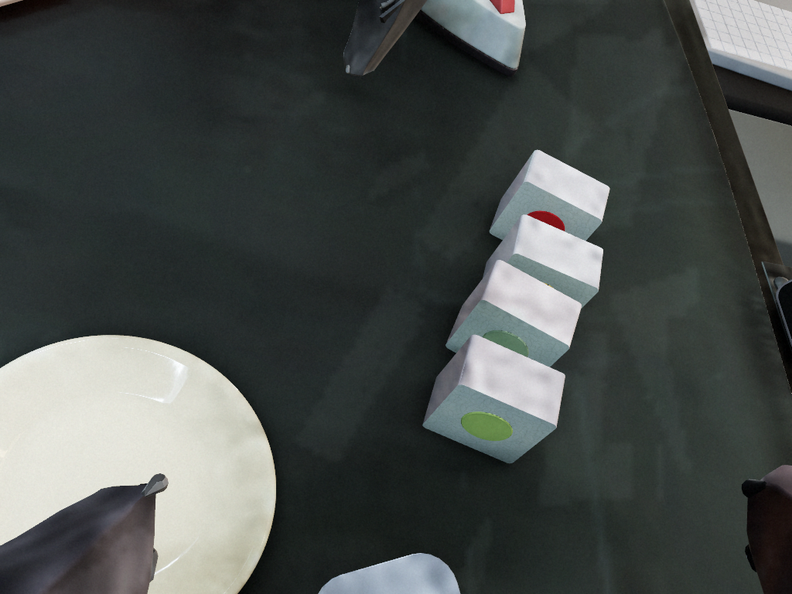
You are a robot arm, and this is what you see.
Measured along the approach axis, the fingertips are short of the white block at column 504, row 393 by 148 mm.
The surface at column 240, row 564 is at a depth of 231 mm.
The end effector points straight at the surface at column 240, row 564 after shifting 52 mm to the left and 120 mm down.
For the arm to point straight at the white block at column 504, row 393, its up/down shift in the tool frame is 94 mm down.
